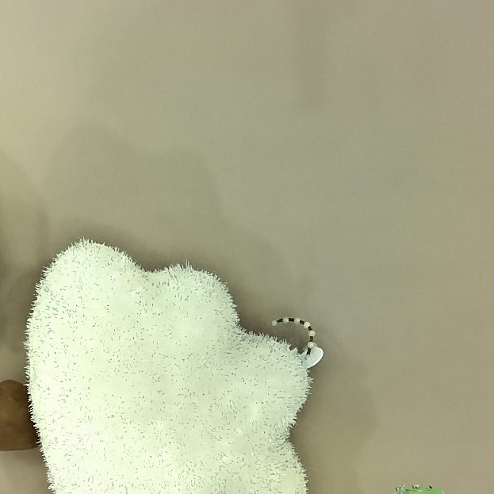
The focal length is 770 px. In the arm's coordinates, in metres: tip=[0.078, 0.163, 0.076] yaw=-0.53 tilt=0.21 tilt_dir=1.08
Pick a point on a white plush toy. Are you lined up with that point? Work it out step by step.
White plush toy: at (116, 396)
Going straight down, the gripper lands at: (163, 439)
Error right in the picture ~ -0.011 m
Error up in the picture ~ 0.010 m
Picture right, in the arm's axes = (cos(yaw), sin(yaw)) = (cos(-0.53), sin(-0.53)) = (0.863, -0.506)
Picture up, in the arm's axes = (-sin(yaw), cos(yaw)) = (0.506, 0.863)
Move = error right * picture right + error up * picture up = -0.011 * (0.863, -0.506) + 0.010 * (0.506, 0.863) = (-0.004, 0.014) m
Target = tip + move = (0.078, 0.163) + (-0.004, 0.014) = (0.074, 0.177) m
Distance to move = sqrt((-0.004)**2 + 0.014**2) = 0.015 m
Lined up (within 0.02 m)? 0.015 < 0.02, so yes
